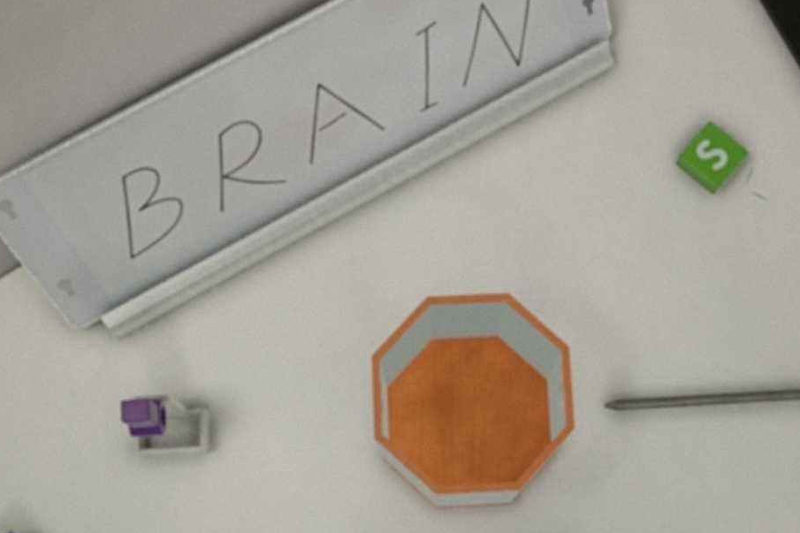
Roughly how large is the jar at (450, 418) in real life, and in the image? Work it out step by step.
Real span ≈ 11.2 cm
Edge pixels: (399, 475), (540, 320)
Apparent span = √((540 - 399)² + (475 - 320)²) = 210 px
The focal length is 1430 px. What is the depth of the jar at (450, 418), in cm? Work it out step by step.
Depth = focal length × real span / apparent span = 1430 × 11.2 / 210 = 76.3 cm
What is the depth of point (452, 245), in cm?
82.3
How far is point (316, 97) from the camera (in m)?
0.76
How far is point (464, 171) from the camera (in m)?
0.83
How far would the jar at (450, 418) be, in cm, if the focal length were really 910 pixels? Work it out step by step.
Depth = focal length × real span / apparent span = 910 × 11.2 / 210 = 48.5 cm
